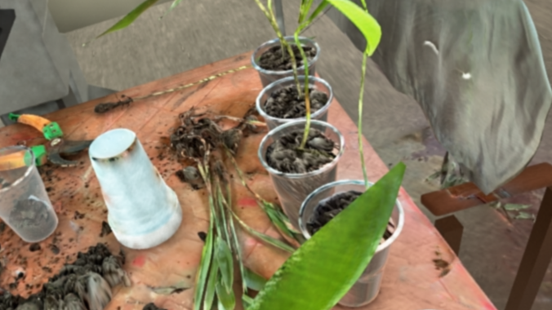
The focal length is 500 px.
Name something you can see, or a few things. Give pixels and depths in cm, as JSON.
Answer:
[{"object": "clear plastic cup", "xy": [4, 170], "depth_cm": 50.4}, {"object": "planted cup", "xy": [304, 156], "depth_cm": 43.4}]

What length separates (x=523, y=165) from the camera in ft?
1.947

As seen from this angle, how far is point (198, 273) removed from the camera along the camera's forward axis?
0.447 m

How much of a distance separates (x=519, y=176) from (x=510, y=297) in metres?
0.328

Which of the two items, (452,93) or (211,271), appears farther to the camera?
(452,93)

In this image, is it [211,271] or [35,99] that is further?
[35,99]

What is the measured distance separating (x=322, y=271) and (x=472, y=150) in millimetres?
555

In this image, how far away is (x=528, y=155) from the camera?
58.2cm

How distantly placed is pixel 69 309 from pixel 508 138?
0.498 metres

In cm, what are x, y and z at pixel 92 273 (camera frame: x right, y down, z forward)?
(-16.9, 10.9, 44.0)

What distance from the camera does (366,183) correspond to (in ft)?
1.154

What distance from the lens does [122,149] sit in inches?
17.03

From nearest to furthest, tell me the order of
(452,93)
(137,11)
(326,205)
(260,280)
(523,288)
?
(137,11)
(326,205)
(260,280)
(452,93)
(523,288)

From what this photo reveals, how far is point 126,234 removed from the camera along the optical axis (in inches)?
18.69

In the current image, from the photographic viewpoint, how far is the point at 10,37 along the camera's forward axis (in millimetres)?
791

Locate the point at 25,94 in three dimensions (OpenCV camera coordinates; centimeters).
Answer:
(-44.5, -10.8, 85.5)

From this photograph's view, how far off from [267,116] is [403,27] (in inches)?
14.62

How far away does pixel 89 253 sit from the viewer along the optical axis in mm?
483
